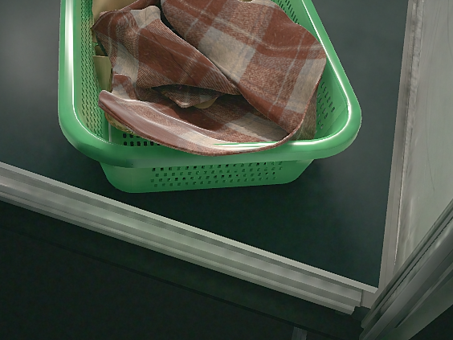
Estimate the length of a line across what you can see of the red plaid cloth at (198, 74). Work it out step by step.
Actual size ≈ 20.6 cm
Opposite edges: (112, 74), (322, 74)
Apparent size = 322 - 112 = 210 px
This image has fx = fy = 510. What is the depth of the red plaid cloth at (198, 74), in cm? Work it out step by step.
Distance from the camera = focal length × actual size / apparent size = 510 × 20.6 / 210 = 50.0 cm
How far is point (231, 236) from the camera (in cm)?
48.2
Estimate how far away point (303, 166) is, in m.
0.500
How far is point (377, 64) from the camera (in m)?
0.697
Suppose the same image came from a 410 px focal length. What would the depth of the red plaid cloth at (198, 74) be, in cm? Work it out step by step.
Distance from the camera = focal length × actual size / apparent size = 410 × 20.6 / 210 = 40.2 cm
